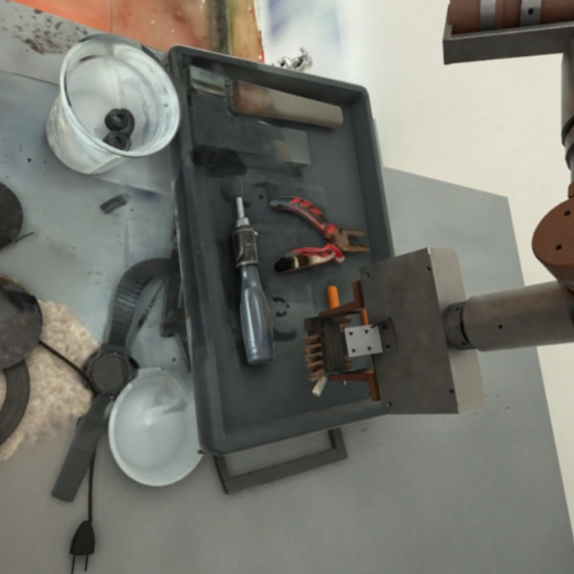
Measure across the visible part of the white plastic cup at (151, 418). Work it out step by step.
Physical span ≈ 11.0 cm
Opposite edges: (145, 373), (161, 485)
Apparent span = sqrt((161 - 145)^2 + (485 - 373)^2) = 113 px
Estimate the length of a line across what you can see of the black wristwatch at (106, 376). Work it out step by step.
Physical span ≈ 25.3 cm
Opposite edges: (58, 499), (153, 258)
Apparent span = sqrt((153 - 58)^2 + (499 - 258)^2) = 259 px
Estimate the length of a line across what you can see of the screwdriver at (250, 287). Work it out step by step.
Physical span ≈ 18.5 cm
Opposite edges: (238, 197), (261, 363)
Apparent span = sqrt((261 - 238)^2 + (363 - 197)^2) = 168 px
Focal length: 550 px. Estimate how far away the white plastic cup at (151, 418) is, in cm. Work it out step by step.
Distance from the camera = focal length * physical span / apparent span = 550 * 11.0 / 113 = 53.5 cm
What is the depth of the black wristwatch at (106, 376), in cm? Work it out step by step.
Distance from the camera = focal length * physical span / apparent span = 550 * 25.3 / 259 = 53.7 cm
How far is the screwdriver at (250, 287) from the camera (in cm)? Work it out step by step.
Distance from the camera = focal length * physical span / apparent span = 550 * 18.5 / 168 = 60.6 cm
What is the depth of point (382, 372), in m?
0.524
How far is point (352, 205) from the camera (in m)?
0.754
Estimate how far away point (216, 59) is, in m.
0.616
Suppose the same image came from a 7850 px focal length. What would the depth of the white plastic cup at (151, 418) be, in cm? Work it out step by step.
Distance from the camera = focal length * physical span / apparent span = 7850 * 11.0 / 113 = 764.2 cm
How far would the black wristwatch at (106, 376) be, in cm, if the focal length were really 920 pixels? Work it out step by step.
Distance from the camera = focal length * physical span / apparent span = 920 * 25.3 / 259 = 89.9 cm
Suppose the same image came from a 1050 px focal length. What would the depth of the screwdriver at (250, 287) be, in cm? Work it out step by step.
Distance from the camera = focal length * physical span / apparent span = 1050 * 18.5 / 168 = 115.6 cm
